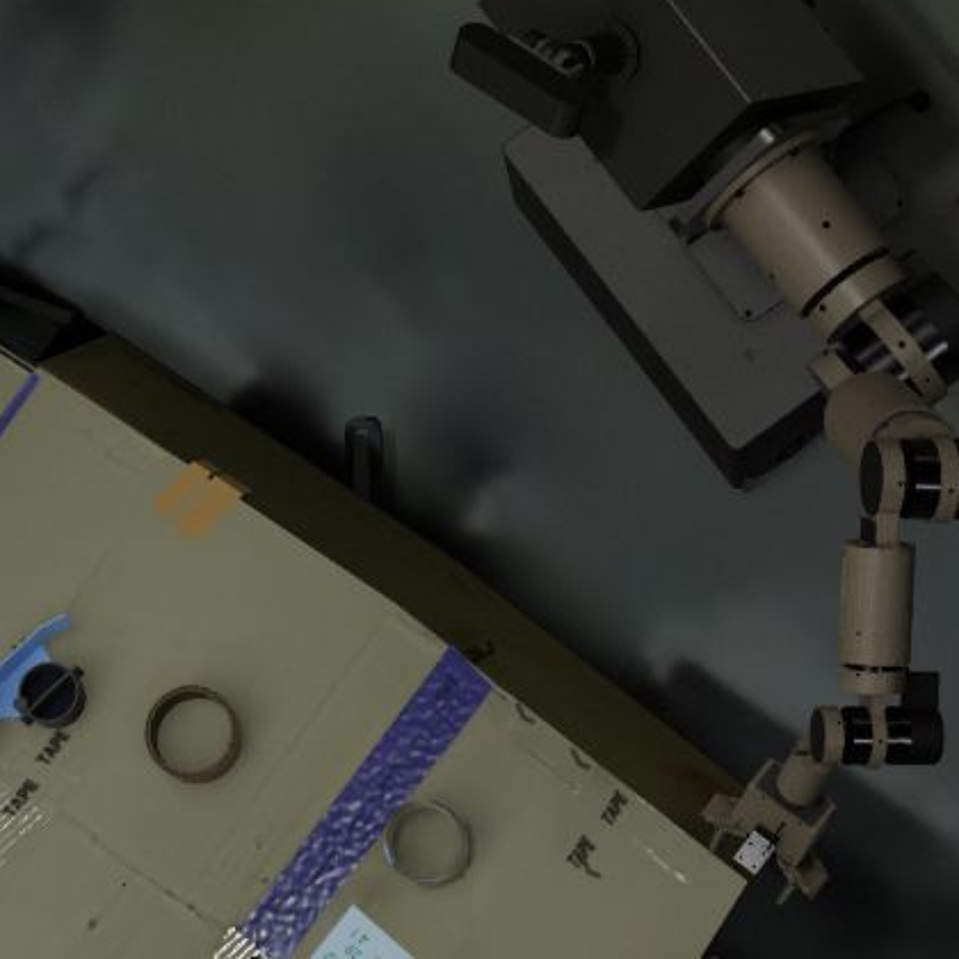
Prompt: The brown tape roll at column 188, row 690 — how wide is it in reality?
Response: ~0.11 m.

